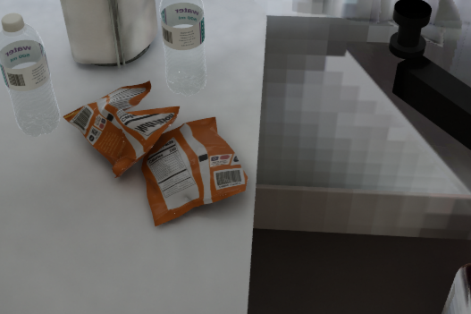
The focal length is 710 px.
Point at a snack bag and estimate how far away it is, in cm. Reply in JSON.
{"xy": [197, 158], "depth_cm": 96.2}
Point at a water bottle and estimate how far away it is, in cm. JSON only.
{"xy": [190, 55], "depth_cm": 104.3}
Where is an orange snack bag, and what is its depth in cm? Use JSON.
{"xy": [109, 140], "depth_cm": 99.5}
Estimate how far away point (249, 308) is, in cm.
172.2
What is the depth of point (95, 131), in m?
1.005
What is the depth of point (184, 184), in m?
0.943
